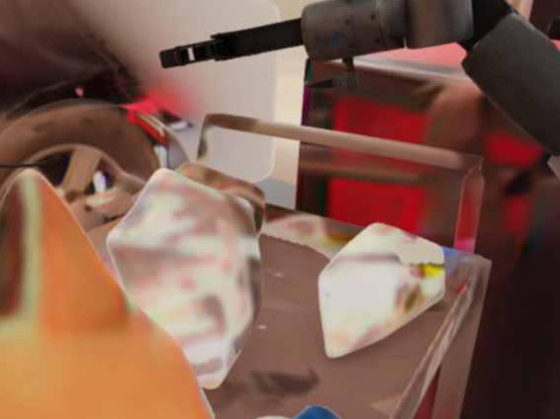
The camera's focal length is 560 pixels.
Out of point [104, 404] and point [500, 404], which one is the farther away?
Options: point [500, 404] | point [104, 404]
point [500, 404]
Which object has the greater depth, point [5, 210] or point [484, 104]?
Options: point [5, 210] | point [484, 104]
point [484, 104]
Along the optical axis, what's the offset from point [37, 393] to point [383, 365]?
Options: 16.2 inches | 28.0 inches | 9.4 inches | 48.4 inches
9.4 inches
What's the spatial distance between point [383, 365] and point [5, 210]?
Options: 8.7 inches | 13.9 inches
13.9 inches
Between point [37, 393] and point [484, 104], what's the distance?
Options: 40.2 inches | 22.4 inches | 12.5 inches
22.4 inches
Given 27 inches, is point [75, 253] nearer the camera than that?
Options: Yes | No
Yes
